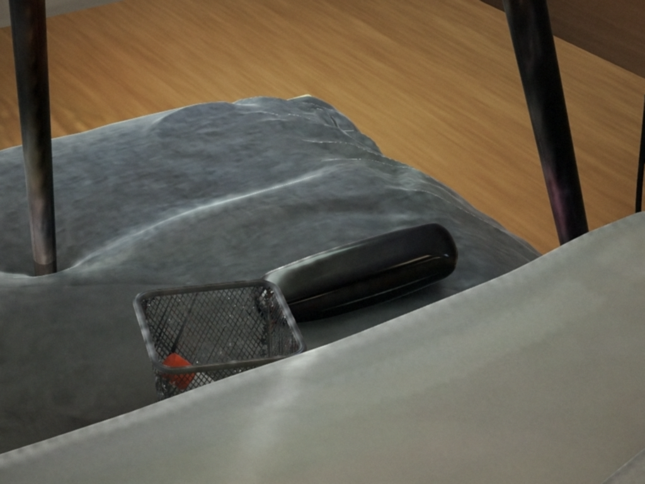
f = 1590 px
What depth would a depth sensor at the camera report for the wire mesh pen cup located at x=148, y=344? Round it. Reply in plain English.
Estimated at 100 centimeters.
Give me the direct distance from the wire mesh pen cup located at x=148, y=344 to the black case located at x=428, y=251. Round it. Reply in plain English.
Roughly 30 centimeters.
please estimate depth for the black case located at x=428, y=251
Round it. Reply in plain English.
It's roughly 122 centimeters from the lens.
